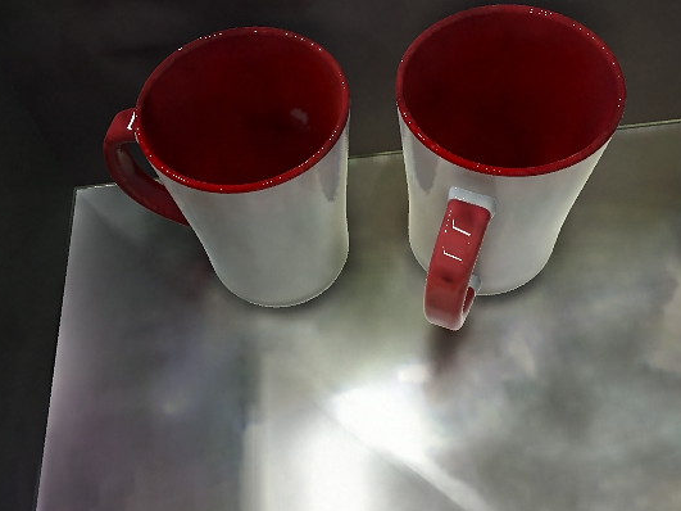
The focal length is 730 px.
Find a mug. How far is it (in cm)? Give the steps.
Location: (252, 122)
Endpoints: (161, 63), (348, 234)
Size in pixels = sqrt((348 - 161)^2 + (234 - 63)^2) = 253 px
Physical size ≈ 11.8 cm
Depth = focal length * physical size / size in pixels = 730 * 11.8 / 253 = 34.0 cm
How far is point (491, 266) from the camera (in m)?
0.34
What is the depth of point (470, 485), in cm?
33.2
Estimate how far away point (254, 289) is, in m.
0.36
